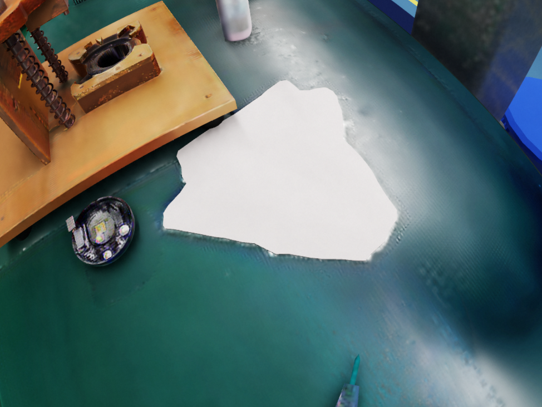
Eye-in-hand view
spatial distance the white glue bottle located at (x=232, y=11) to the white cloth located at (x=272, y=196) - 16 cm
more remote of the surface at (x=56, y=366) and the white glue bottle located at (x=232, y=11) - the white glue bottle located at (x=232, y=11)
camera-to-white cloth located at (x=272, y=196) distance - 18 cm
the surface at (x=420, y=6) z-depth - 26 cm
